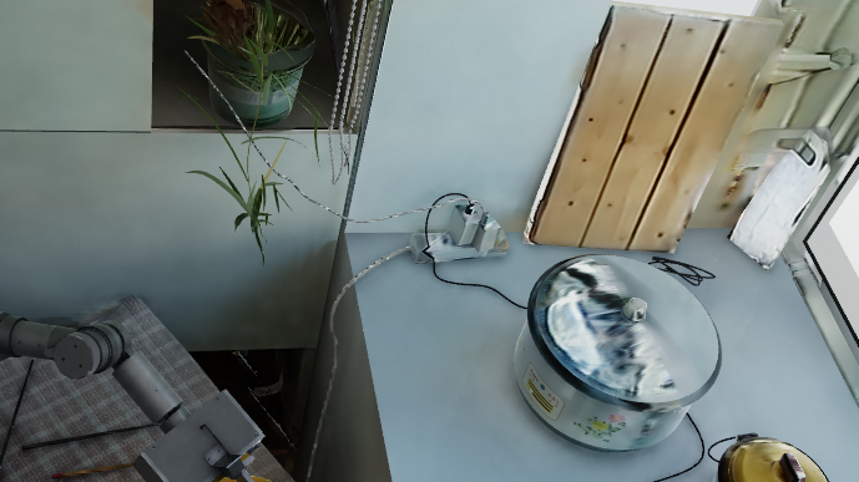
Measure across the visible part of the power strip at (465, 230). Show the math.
Physical size ≈ 14.6 cm
Edge pixels: (411, 236), (501, 227)
Apparent size = √((501 - 411)² + (236 - 227)²) = 90 px
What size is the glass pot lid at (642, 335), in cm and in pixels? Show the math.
Physical size ≈ 26.9 cm
Edge pixels: (541, 285), (713, 371)
Apparent size = √((713 - 541)² + (371 - 285)²) = 192 px
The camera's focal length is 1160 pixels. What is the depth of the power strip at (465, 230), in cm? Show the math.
Distance from the camera = focal length · physical size / apparent size = 1160 · 14.6 / 90 = 188.2 cm
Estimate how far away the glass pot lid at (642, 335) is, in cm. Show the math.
Distance from the camera = focal length · physical size / apparent size = 1160 · 26.9 / 192 = 162.5 cm
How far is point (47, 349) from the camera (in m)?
1.444
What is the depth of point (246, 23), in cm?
157.5
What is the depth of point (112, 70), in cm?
158.8
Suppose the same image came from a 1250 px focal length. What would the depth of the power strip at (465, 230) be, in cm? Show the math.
Distance from the camera = focal length · physical size / apparent size = 1250 · 14.6 / 90 = 202.8 cm
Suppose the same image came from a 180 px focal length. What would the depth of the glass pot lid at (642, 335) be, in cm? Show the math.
Distance from the camera = focal length · physical size / apparent size = 180 · 26.9 / 192 = 25.2 cm
